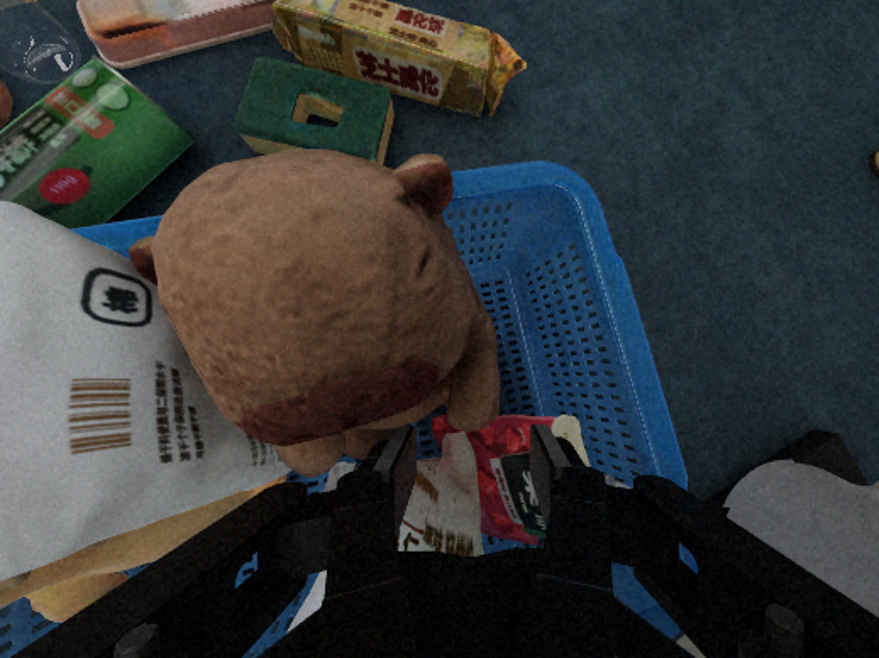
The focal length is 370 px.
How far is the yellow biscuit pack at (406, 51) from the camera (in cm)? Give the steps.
Real span ~ 18.2 cm
Edges: (274, 11), (507, 82)
Span in pixels = sqrt((507 - 274)**2 + (82 - 11)**2) = 244 px
Distance from the camera = focal length * real span / span in pixels = 370 * 18.2 / 244 = 27.6 cm
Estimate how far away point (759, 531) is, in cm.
26.0
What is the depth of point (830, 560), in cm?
22.1
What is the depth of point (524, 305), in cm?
30.7
